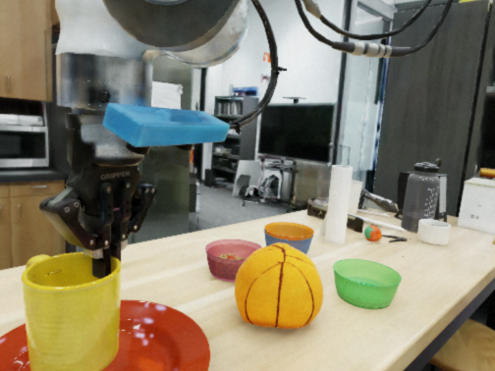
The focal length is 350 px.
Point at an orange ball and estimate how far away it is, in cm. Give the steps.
Position in the image: (273, 294)
Edges: (234, 281), (322, 289)
Apparent size = sqrt((322 - 234)^2 + (289 - 281)^2) = 88 px
Actual size: about 13.3 cm
Depth = focal length * actual size / apparent size = 350 * 13.3 / 88 = 52.9 cm
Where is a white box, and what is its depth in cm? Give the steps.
Position in the image: (488, 215)
Edges: (477, 231), (488, 179)
Apparent size = sqrt((488 - 477)^2 + (231 - 179)^2) = 53 px
Actual size: about 18.6 cm
Depth = focal length * actual size / apparent size = 350 * 18.6 / 53 = 122.8 cm
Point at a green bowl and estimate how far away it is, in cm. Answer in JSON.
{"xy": [367, 290], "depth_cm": 58.4}
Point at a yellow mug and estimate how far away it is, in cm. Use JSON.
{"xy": [64, 316], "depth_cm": 31.1}
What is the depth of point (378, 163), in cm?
176.4
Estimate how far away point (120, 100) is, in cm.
31.8
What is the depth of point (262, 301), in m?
0.49
